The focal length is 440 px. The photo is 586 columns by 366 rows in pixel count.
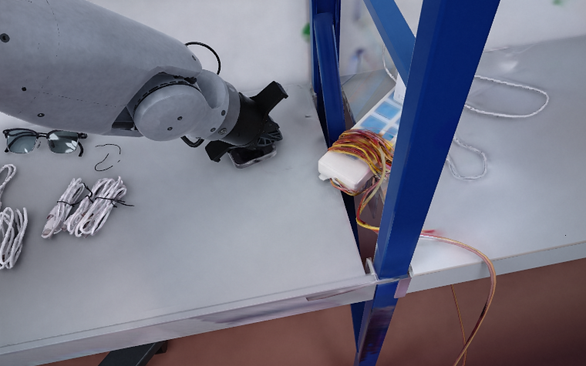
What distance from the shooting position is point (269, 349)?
1.226 m

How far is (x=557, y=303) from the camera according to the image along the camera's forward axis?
1.254 metres

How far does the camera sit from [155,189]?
0.654 m

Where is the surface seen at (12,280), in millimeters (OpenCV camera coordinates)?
(-370, 129, 576)

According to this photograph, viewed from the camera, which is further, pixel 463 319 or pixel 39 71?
pixel 463 319

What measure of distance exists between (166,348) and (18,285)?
725mm

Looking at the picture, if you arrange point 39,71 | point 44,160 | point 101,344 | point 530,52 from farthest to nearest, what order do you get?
point 530,52, point 44,160, point 101,344, point 39,71

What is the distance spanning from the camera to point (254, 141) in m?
0.588

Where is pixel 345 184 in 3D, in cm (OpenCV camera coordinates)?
(7.4, 0.2, 61.1)

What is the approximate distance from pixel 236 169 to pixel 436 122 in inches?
15.39

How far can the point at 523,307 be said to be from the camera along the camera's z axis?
4.113ft

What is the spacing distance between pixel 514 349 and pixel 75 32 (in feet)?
4.209

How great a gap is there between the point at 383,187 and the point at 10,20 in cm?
47.7

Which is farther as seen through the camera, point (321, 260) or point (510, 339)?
point (510, 339)

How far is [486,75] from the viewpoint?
2.481 feet

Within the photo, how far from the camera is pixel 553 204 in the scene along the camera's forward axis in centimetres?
59.3

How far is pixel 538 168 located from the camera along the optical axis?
631 mm
